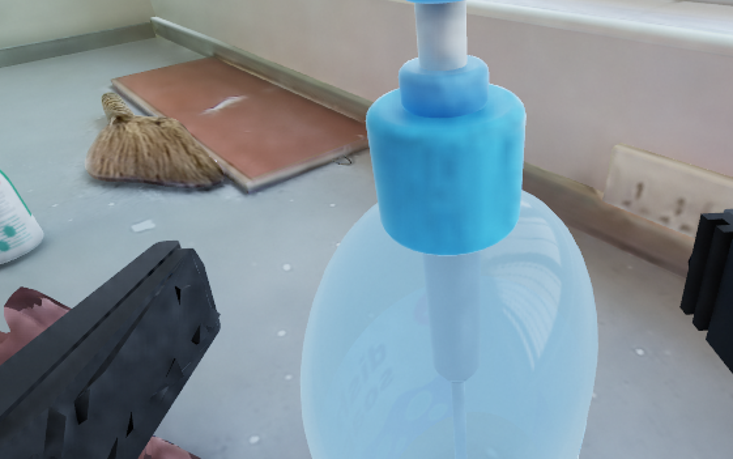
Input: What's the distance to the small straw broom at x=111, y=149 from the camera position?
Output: About 69.7cm from the camera.
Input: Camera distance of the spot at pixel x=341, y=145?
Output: 63.6cm or so.
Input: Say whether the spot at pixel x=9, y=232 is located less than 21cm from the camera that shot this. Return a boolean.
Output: False
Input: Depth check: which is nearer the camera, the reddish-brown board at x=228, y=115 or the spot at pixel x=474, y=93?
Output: The spot at pixel x=474, y=93 sits closer.
